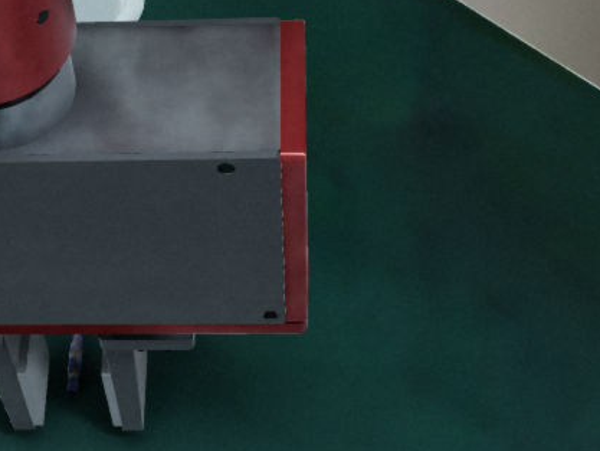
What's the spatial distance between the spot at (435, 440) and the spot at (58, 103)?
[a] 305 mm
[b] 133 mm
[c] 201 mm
c
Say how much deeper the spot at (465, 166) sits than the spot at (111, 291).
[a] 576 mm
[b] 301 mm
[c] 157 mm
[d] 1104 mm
c
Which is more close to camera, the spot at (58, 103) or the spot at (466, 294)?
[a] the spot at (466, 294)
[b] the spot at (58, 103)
b
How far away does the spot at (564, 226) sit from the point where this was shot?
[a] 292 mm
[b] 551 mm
b
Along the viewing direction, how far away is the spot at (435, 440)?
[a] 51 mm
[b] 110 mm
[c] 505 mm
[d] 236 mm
c
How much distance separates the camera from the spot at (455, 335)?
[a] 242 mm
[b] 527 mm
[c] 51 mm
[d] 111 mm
b
